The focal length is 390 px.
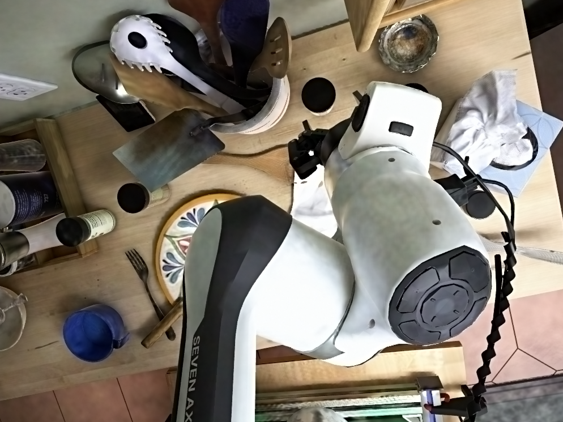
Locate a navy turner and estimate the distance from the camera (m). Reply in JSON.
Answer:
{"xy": [248, 18], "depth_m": 0.444}

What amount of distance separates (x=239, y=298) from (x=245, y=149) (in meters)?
0.489

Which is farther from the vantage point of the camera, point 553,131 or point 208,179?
point 208,179

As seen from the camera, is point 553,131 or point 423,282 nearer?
point 423,282

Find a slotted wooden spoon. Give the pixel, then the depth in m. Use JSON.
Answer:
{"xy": [272, 46], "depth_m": 0.453}

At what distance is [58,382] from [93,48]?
28.59 inches

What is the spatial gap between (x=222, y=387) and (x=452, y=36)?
0.643 meters

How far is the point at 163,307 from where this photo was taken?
30.67 inches

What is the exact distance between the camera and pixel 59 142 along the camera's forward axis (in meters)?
0.735

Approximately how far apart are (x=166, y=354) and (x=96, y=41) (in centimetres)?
59.7

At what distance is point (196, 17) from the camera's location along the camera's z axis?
0.446 metres

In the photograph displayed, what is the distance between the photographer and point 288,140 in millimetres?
693

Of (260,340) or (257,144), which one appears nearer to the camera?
(257,144)

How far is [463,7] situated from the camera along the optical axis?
62.3 centimetres

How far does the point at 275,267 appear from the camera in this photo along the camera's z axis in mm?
263

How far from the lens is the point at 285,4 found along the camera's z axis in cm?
51.6

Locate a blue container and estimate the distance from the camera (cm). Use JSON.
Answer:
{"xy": [102, 332], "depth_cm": 80.2}

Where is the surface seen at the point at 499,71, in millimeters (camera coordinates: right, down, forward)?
(274, -176, 493)

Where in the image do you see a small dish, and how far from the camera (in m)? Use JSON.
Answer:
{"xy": [413, 47], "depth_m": 0.640}

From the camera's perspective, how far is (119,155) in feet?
1.500

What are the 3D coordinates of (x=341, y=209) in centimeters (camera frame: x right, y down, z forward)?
(4.9, -0.1, 32.2)
